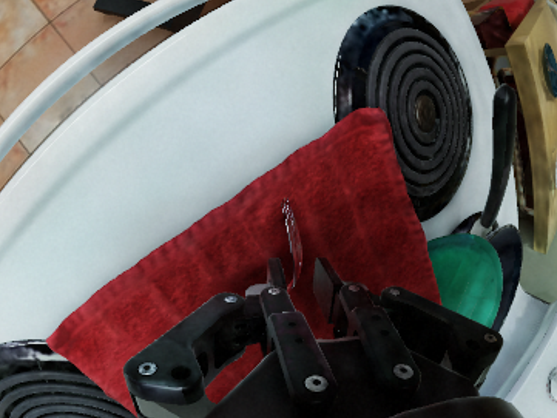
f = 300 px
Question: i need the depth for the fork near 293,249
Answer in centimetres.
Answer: 16.7

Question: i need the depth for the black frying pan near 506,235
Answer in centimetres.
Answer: 28.8

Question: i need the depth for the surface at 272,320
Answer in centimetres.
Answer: 9.3

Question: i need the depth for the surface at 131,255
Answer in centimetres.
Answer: 15.4

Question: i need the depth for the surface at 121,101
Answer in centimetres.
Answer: 13.1

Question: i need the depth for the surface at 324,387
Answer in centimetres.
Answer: 6.2

